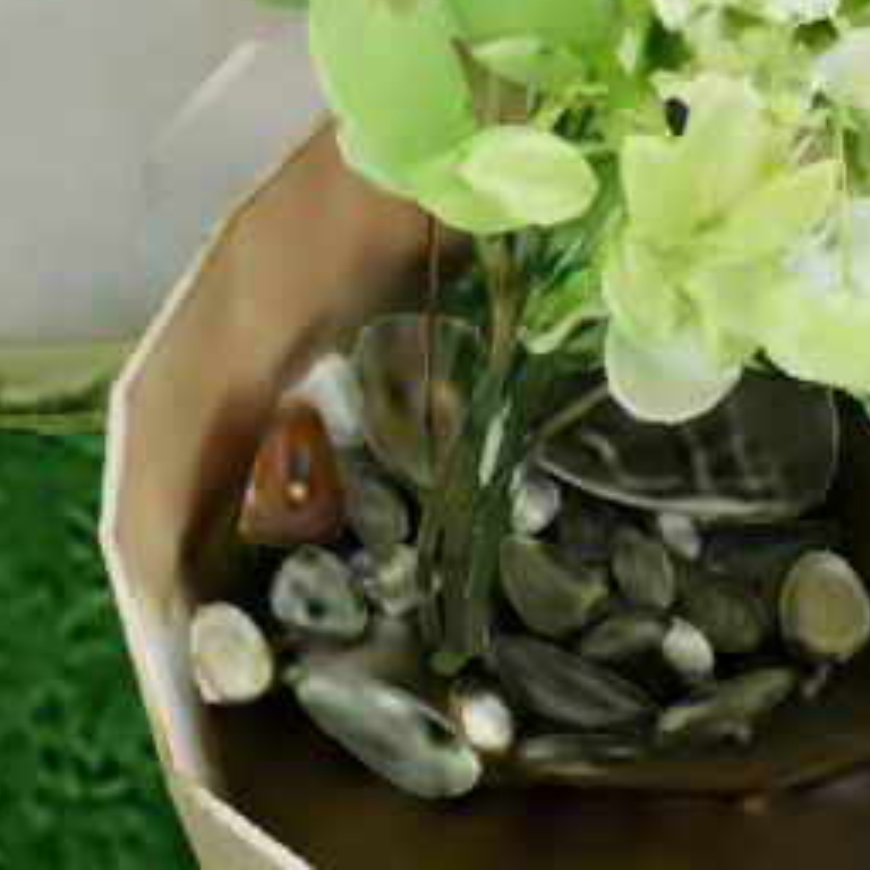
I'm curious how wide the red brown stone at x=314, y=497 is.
1.8 cm
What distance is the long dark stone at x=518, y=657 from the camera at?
77.0 cm
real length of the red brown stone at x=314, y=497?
2.7 cm
